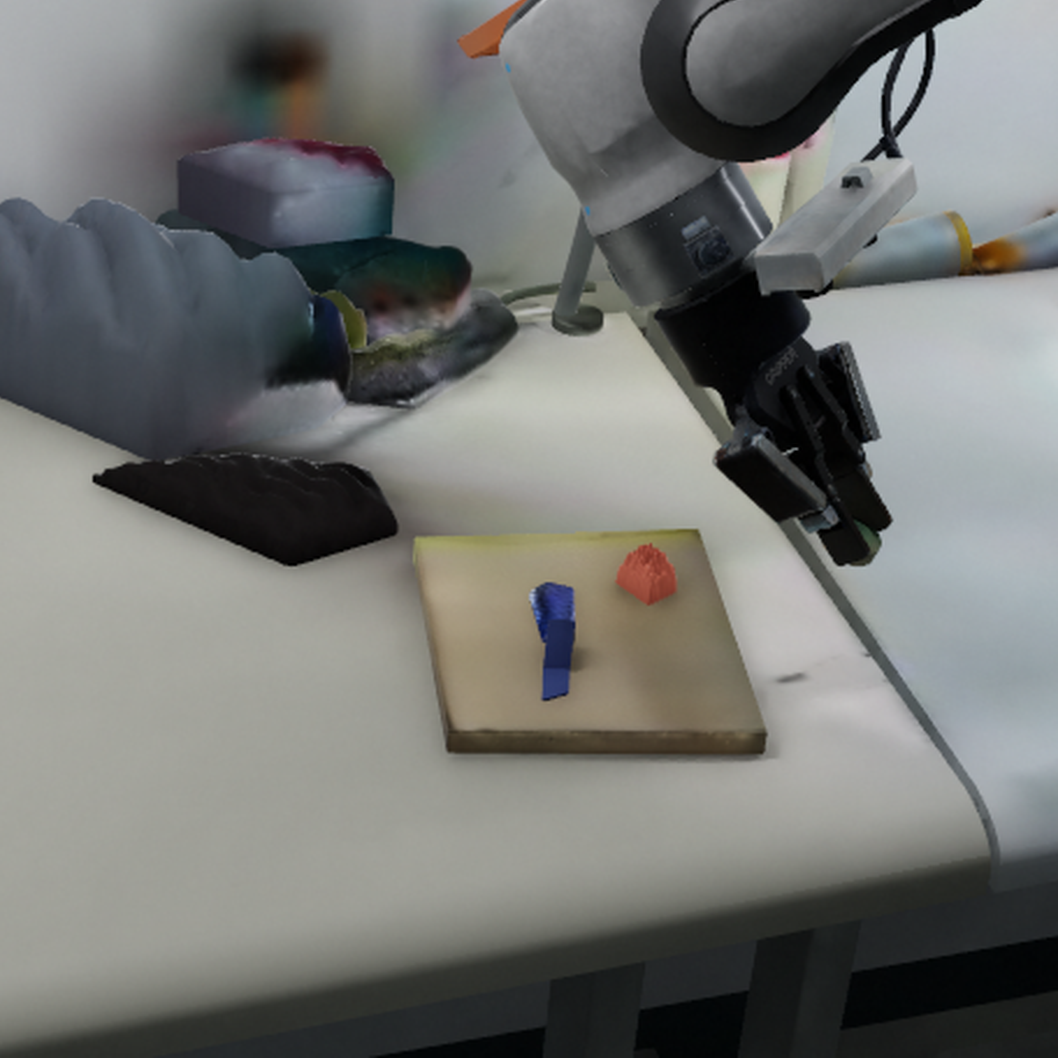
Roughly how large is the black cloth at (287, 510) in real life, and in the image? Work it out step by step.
Actual span ≈ 17.3 cm
Edge pixels: (128, 497), (396, 520)
Apparent span = √((396 - 128)² + (520 - 497)²) = 269 px
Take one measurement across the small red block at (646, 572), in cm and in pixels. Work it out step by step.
Actual span ≈ 3.5 cm
Edge pixels: (626, 559), (674, 591)
Apparent span = √((674 - 626)² + (591 - 559)²) = 58 px
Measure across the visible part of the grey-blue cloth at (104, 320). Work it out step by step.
Actual span ≈ 14.9 cm
Edge pixels: (70, 426), (139, 213)
Apparent span = √((139 - 70)² + (426 - 213)²) = 224 px
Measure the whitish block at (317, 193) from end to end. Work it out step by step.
Actual span ≈ 15.0 cm
Edge pixels: (178, 193), (394, 193)
Apparent span = 394 - 178 = 216 px
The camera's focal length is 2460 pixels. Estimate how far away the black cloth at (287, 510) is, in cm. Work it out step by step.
Distance = focal length × actual span / apparent span = 2460 × 17.3 / 269 = 158.2 cm
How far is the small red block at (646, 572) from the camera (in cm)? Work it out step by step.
Distance = focal length × actual span / apparent span = 2460 × 3.5 / 58 = 148.4 cm
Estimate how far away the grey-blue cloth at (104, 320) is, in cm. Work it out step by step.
Distance = focal length × actual span / apparent span = 2460 × 14.9 / 224 = 163.6 cm
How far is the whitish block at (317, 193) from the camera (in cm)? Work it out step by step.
Distance = focal length × actual span / apparent span = 2460 × 15.0 / 216 = 170.8 cm
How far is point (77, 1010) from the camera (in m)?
1.215
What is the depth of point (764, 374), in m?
1.343
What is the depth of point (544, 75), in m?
1.298
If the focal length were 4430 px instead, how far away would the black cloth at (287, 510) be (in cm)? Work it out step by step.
Distance = focal length × actual span / apparent span = 4430 × 17.3 / 269 = 284.9 cm
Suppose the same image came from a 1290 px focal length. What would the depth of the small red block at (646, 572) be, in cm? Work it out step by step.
Distance = focal length × actual span / apparent span = 1290 × 3.5 / 58 = 77.8 cm
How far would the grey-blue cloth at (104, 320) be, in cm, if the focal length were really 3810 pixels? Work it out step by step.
Distance = focal length × actual span / apparent span = 3810 × 14.9 / 224 = 253.4 cm
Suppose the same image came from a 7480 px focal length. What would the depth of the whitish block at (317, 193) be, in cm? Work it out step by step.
Distance = focal length × actual span / apparent span = 7480 × 15.0 / 216 = 519.4 cm
